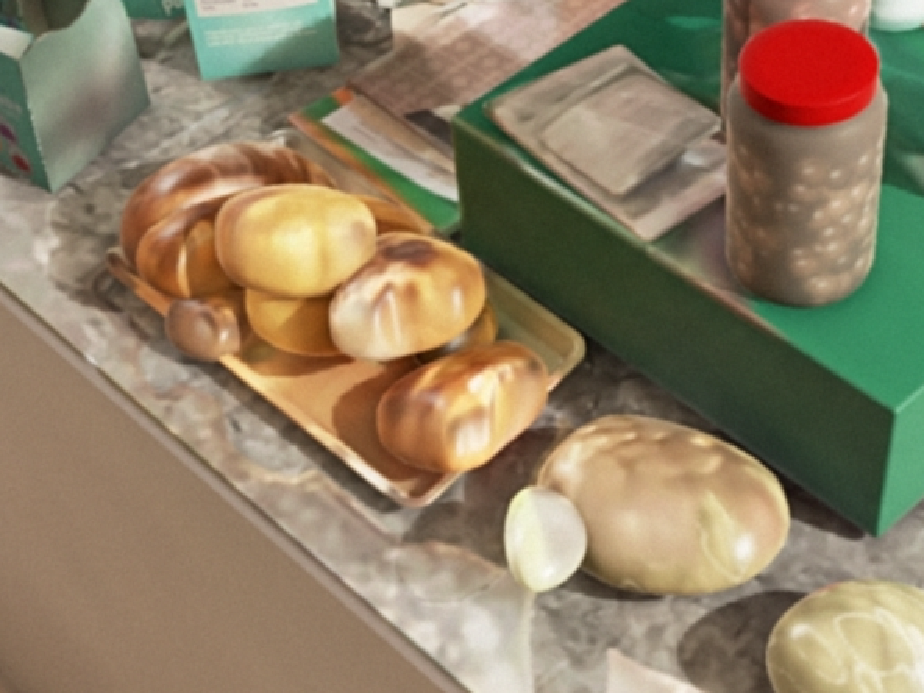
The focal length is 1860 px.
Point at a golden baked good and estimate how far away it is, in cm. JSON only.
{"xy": [275, 228], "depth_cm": 115.7}
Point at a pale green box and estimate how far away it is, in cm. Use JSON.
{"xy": [60, 130], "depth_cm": 131.2}
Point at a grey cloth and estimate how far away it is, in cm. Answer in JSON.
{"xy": [654, 147], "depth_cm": 114.3}
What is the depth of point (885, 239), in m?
1.103
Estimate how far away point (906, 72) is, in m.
1.205
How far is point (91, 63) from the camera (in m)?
1.305
